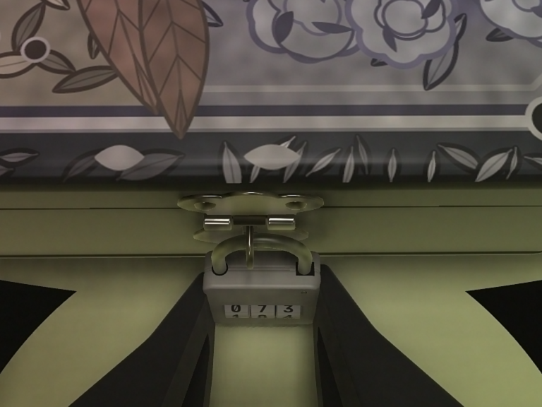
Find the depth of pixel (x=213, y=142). 7.7cm
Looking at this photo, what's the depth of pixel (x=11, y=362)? 13.5cm
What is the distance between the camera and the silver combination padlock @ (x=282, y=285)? 11.4cm
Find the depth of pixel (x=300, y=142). 7.7cm
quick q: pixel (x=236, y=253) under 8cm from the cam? No
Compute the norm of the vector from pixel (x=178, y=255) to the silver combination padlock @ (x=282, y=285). 3.7cm
